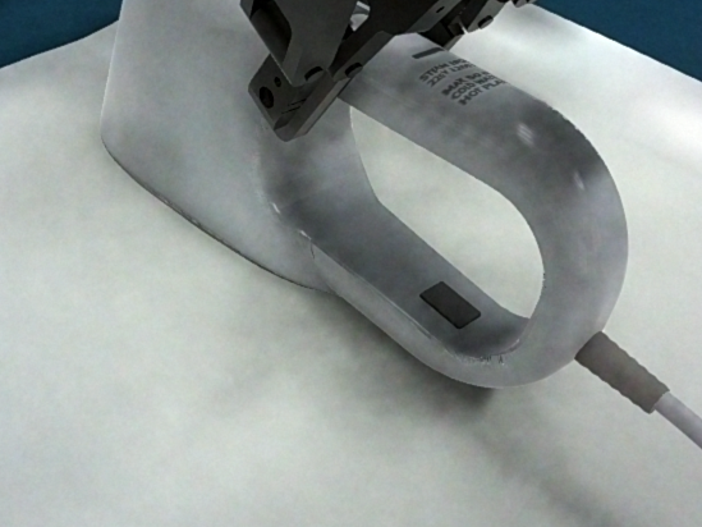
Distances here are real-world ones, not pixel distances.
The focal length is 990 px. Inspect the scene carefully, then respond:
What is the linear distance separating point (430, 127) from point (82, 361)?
120mm

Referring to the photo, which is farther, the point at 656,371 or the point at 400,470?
the point at 656,371

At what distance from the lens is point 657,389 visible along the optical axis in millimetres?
257

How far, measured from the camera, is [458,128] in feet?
0.841

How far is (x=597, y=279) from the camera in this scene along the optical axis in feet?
0.821

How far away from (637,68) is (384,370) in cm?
26.1

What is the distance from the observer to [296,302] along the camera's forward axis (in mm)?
319

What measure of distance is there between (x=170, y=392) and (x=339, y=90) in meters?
0.098

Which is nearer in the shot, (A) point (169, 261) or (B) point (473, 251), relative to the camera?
(A) point (169, 261)

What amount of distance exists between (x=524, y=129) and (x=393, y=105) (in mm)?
39

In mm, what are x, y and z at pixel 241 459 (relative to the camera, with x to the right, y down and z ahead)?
(-30, 53, 271)

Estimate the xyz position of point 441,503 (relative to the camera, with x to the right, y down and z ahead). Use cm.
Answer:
(2.5, 6.6, 27.3)

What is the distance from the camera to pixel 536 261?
358mm

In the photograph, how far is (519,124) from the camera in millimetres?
249

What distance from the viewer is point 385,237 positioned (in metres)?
0.324

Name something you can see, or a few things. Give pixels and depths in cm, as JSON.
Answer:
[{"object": "white handheld appliance", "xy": [327, 215], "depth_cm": 32.6}, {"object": "white power cord", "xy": [697, 429], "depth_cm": 25.4}]

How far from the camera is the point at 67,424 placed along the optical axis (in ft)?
0.889
